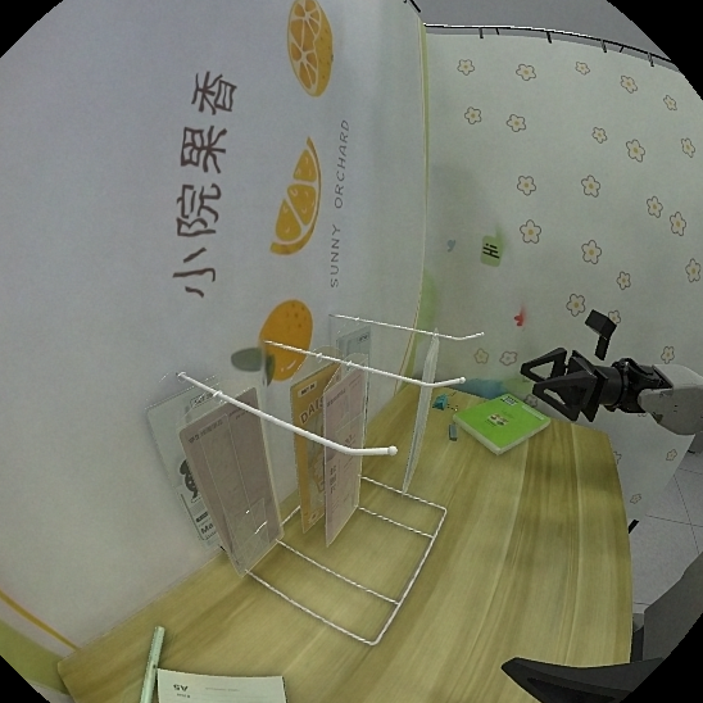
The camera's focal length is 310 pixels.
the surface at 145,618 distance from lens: 21.7 centimetres
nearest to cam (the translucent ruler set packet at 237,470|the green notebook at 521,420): The translucent ruler set packet
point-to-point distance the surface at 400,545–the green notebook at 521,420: 44.9 centimetres
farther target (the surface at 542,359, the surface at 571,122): The surface at 571,122
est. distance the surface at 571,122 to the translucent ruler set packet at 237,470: 91.3 centimetres
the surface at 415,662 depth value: 21.5 centimetres
